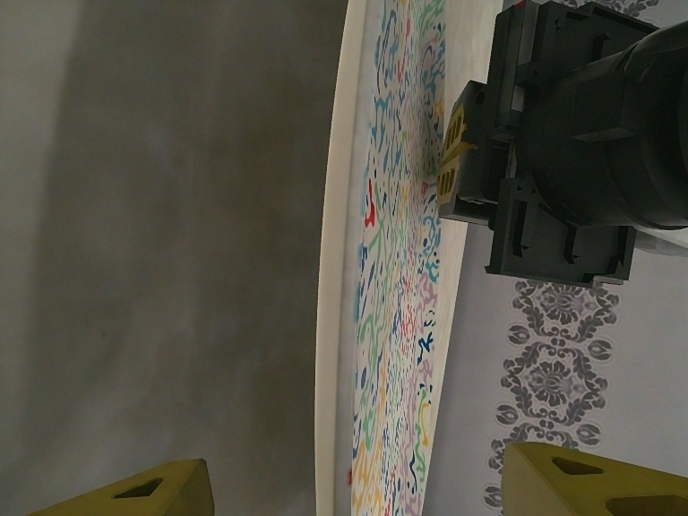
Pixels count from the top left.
Which of the point at (227,184) or the point at (606,319) is nearest the gripper's fingertips?
=> The point at (227,184).
As seen by the hand camera, should the hand move up or down to line up on the point at (3,103)?
=> Up.
need to line the fingers up with the point at (3,103), which way, left or right?
=> Left.
Let me know the depth of the point at (3,103). Measure in m.
=> 0.082 metres.
